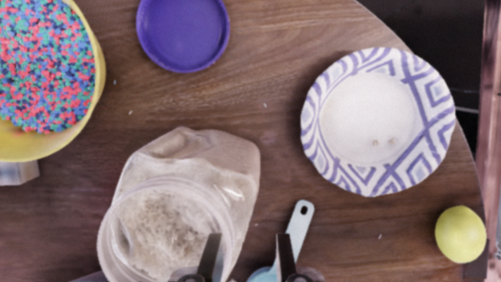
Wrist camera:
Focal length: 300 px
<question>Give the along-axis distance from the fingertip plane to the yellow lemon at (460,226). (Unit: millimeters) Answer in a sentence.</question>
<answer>Along the tool axis, the yellow lemon at (460,226) sits beyond the tool tip by 131 millimeters.</answer>
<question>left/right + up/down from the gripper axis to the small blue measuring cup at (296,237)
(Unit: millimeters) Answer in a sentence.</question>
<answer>The sideways and vertical offset from the gripper's axis to the small blue measuring cup at (296,237) is 46 millimeters to the right and 83 millimeters down.</answer>
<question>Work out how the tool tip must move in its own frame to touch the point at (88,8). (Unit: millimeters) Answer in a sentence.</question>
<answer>Using the gripper's own axes, the move from the fingertips to the point at (88,8) is 176 millimeters to the left, 165 millimeters up and 176 millimeters forward.</answer>
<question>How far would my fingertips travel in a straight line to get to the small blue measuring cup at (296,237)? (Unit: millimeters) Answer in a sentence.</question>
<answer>Measured from the fingertips, the small blue measuring cup at (296,237) is 182 millimeters away.</answer>
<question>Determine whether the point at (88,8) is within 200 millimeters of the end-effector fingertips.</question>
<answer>No.</answer>
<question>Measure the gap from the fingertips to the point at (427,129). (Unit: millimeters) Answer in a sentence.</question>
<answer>Distance from the claw tips to the point at (427,129) is estimated at 237 millimeters.</answer>
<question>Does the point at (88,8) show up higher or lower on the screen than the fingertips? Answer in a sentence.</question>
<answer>The point at (88,8) is higher in the 2D image.</answer>
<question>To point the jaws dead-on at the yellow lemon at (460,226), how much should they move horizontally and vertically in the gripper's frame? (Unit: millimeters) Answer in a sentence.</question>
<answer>To center the yellow lemon at (460,226) on the tool axis, the gripper moves 211 millimeters to the right and 58 millimeters down.</answer>
